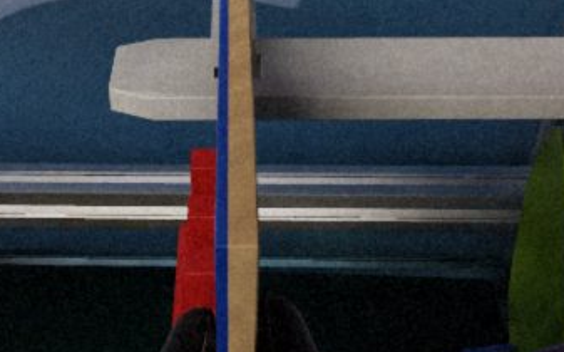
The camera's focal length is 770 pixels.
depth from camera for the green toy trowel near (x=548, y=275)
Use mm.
258 mm
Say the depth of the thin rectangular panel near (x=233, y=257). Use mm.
67 mm
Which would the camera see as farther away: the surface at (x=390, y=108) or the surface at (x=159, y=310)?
the surface at (x=159, y=310)
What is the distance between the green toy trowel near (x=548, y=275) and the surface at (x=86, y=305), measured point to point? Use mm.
337 mm
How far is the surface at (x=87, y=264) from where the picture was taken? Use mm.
578 mm
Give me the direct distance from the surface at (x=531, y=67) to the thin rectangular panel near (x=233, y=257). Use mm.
84 mm
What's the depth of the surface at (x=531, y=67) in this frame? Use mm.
134 mm
